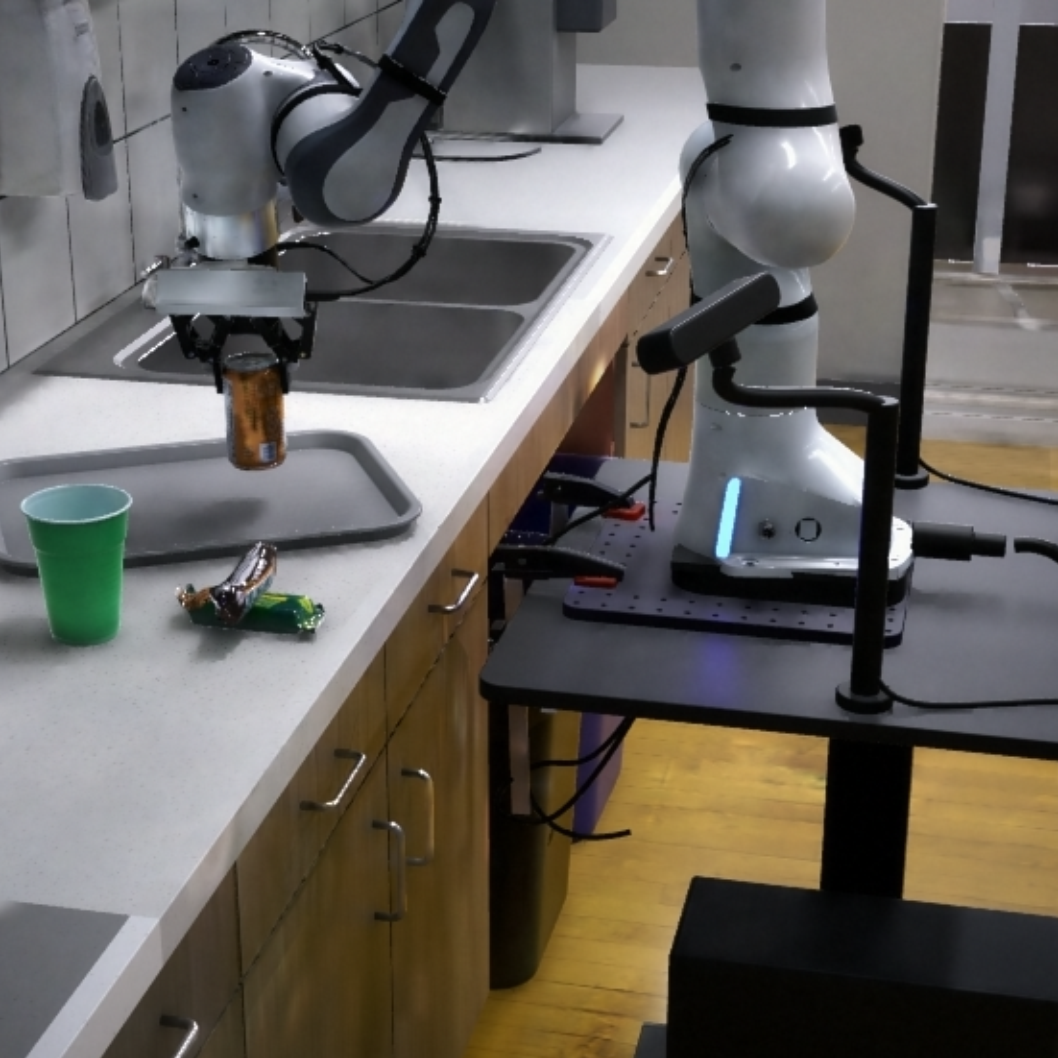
From where the picture was taken, the green plastic cup near (60, 529) is about 1.8 m away.
The Euclidean distance from the low door near (290, 1007) to the green plastic cup near (60, 529) measures 0.4 m.
The object referred to as the can is roughly 0.1 m long.
